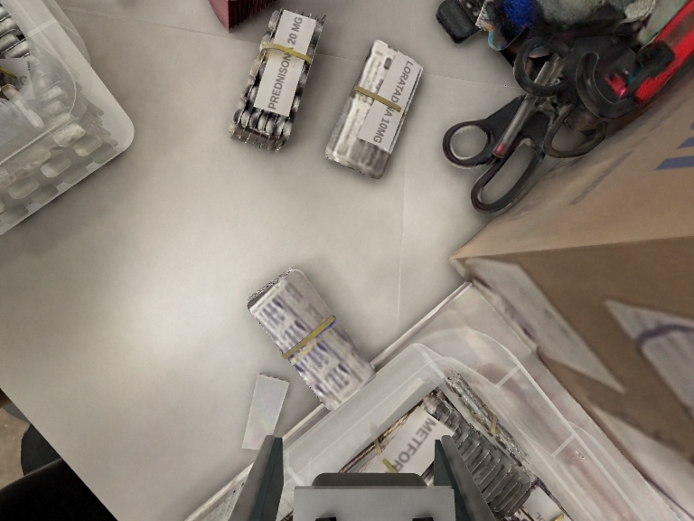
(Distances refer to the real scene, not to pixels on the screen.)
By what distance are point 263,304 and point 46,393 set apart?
18.0cm

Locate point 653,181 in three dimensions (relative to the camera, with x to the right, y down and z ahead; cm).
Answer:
(11.9, -3.1, 15.3)

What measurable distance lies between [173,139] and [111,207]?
0.223 ft

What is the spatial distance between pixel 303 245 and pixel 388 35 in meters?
0.177

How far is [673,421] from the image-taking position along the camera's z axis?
19.1 cm

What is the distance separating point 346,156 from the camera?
0.294 m

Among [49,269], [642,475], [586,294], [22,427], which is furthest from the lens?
[22,427]

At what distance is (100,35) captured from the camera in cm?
29.3

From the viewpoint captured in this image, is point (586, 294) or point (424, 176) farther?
point (424, 176)

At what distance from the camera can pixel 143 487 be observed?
0.295 metres

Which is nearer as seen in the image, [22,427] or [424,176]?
[424,176]

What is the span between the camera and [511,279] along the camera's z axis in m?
0.232

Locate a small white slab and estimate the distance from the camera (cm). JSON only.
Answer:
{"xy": [266, 398], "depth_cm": 29.9}

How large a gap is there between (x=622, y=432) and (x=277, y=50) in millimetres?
350

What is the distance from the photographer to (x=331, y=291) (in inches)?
12.03

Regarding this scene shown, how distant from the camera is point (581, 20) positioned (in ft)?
0.791

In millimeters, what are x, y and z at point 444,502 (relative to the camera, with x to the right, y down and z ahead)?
(16, 41, 66)

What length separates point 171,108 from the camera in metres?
0.297
